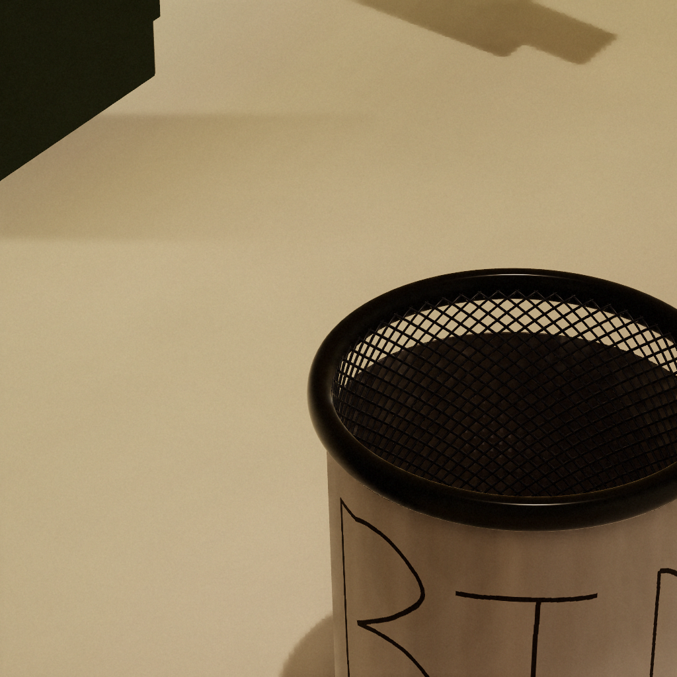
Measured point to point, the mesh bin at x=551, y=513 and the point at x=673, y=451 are 8 centimetres apart.
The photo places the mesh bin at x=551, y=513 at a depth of 53 centimetres.
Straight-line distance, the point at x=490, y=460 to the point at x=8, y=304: 20 centimetres.
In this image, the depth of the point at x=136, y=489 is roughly 71 centimetres.
